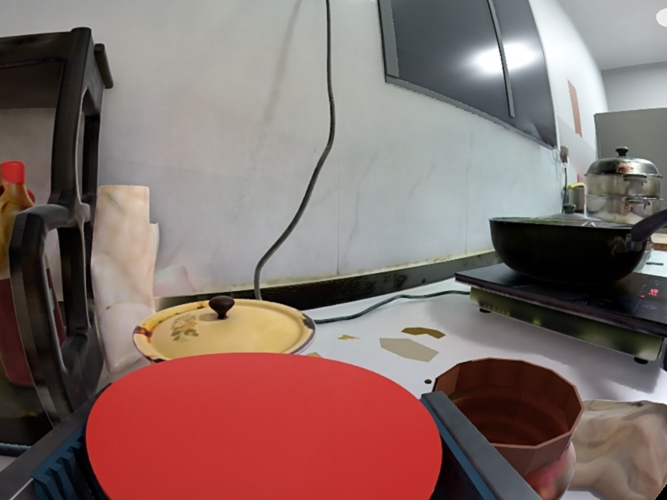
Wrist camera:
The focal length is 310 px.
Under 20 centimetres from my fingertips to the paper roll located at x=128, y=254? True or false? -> False.
